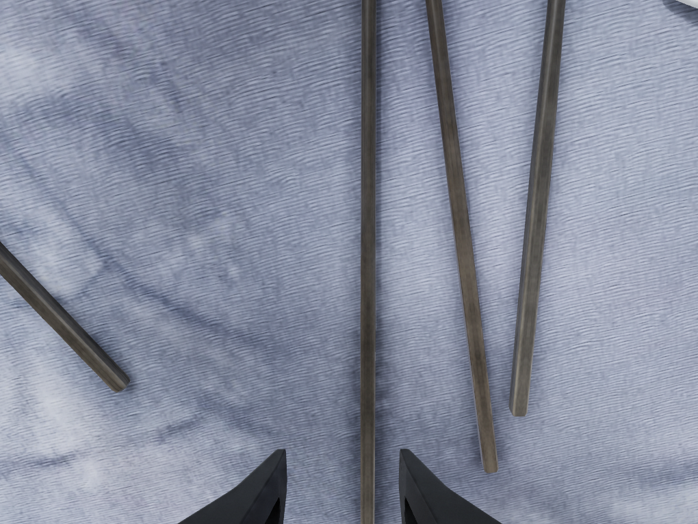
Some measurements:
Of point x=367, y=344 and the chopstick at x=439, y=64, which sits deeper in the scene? point x=367, y=344
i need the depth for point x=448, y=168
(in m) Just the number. 0.159
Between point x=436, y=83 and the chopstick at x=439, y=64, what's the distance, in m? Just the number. 0.006
